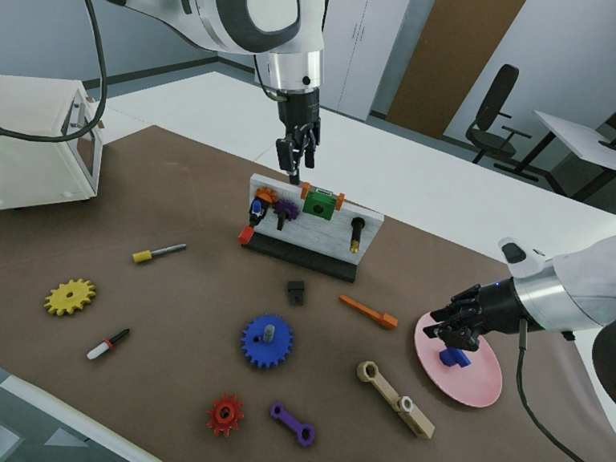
which one closer to camera, the spot at pixel 150,326 or the board near 308,241?
=> spot at pixel 150,326
Would the wedge near 386,318 be more than 990 mm from the camera in this shot? Answer yes or no.
=> no
Which sits in front relative to the camera, the blue t-shaped knob near 450,355 or the spot at pixel 450,453?
=> spot at pixel 450,453
Which sits closer to the camera, the yellow gear near 78,291 or the spot at pixel 209,11, in this frame?
=> spot at pixel 209,11
From the blue t-shaped knob near 450,355, how far is the board near 308,241? Report lengths in millimeters. Digits only.
=> 418
